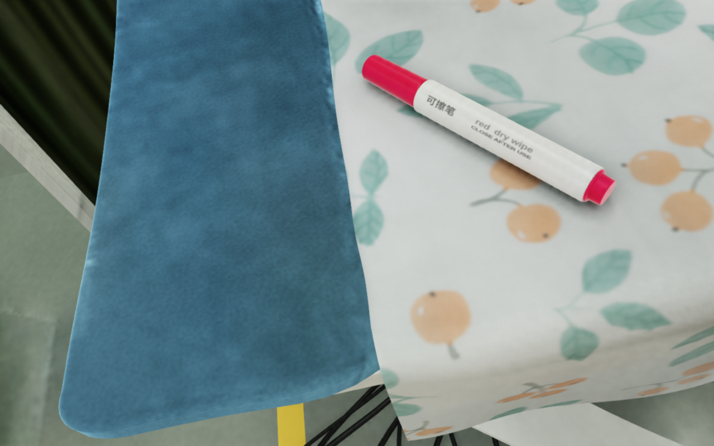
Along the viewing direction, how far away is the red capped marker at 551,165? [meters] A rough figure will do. 0.26 meters.
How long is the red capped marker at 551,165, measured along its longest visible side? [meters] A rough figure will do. 0.10 meters.
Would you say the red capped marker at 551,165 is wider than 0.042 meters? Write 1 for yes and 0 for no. 0
